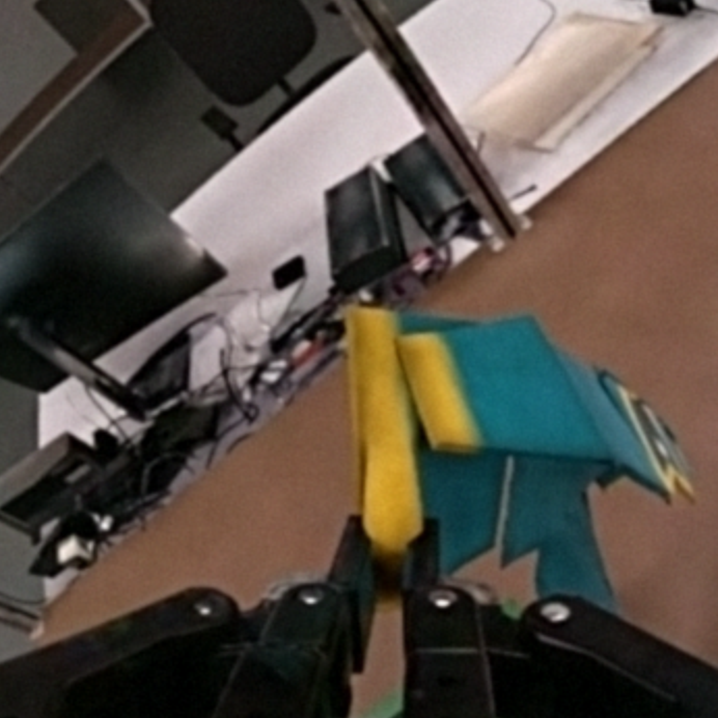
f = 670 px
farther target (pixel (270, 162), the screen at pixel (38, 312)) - Pixel (270, 162)
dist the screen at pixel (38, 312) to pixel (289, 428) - 0.59 metres
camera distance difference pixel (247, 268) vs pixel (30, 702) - 1.32 metres
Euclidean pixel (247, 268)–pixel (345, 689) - 1.33 metres
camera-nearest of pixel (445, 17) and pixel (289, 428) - Pixel (289, 428)
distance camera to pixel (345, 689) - 0.12 metres
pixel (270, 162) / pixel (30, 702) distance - 1.62 metres
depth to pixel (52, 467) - 1.22 metres
